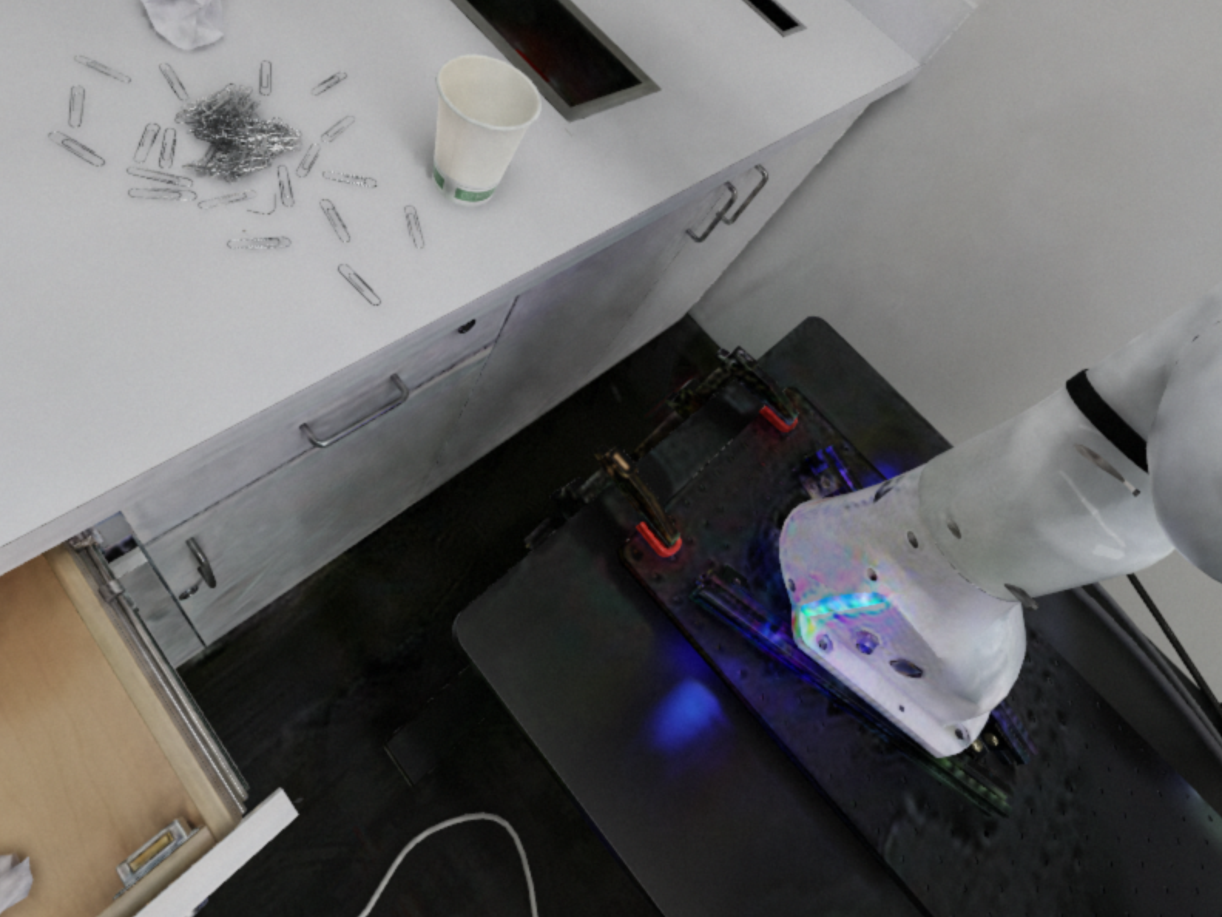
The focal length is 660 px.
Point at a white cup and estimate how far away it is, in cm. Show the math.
Location: (486, 87)
Opposite edges: (436, 129), (526, 132)
Apparent size = √((526 - 436)² + (132 - 129)²) = 90 px
Real size ≈ 7.6 cm
Distance = focal length × real size / apparent size = 660 × 7.6 / 90 = 55.7 cm
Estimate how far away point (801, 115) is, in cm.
88.8
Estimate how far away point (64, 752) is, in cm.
47.0
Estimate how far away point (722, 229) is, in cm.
117.1
